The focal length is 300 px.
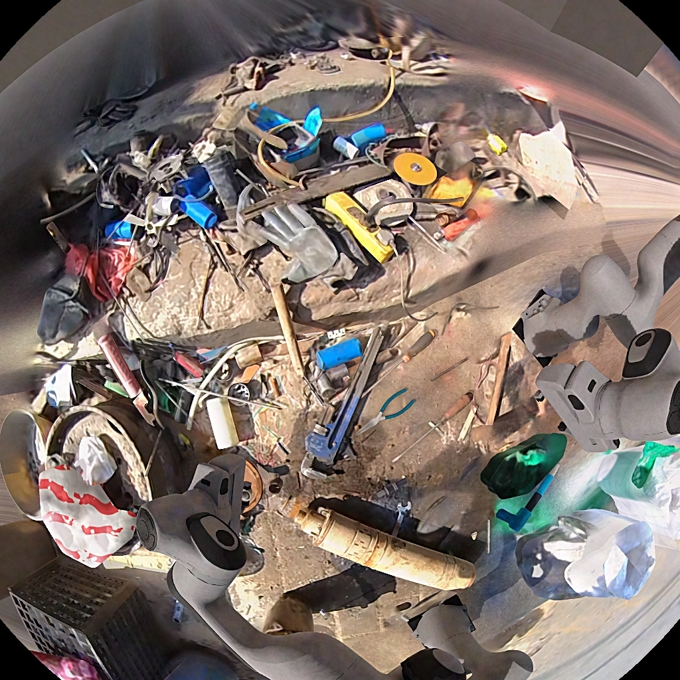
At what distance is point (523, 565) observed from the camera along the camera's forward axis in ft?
1.960

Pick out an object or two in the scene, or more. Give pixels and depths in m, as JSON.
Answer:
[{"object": "clear plastic bag", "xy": [546, 562], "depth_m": 0.564}, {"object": "wooden hammer handle", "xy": [292, 343], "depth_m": 0.672}, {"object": "yellow power strip", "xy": [368, 232], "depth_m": 0.614}, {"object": "grey work glove", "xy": [323, 258], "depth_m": 0.586}, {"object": "black plastic crate", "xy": [119, 598], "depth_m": 0.467}]

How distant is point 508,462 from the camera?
0.650 m

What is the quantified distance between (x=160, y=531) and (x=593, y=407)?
25.44 inches

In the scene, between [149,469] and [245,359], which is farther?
[245,359]

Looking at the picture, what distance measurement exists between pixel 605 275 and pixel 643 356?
29.3 cm

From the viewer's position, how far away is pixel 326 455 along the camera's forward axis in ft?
2.305

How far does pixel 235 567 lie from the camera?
1.103 ft

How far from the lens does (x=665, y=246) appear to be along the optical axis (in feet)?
1.140

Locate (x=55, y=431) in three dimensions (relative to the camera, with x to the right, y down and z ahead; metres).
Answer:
(-0.768, 0.248, 0.534)

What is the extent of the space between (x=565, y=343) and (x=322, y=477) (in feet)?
2.430

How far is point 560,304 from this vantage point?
0.742 meters

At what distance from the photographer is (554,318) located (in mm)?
680

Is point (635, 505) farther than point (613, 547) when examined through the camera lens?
Yes

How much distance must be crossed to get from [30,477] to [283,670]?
113.3 cm

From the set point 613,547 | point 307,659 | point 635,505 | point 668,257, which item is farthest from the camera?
point 635,505

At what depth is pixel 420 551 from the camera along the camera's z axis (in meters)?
0.604

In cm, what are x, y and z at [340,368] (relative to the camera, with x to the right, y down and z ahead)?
(0.1, 7.1, 73.8)
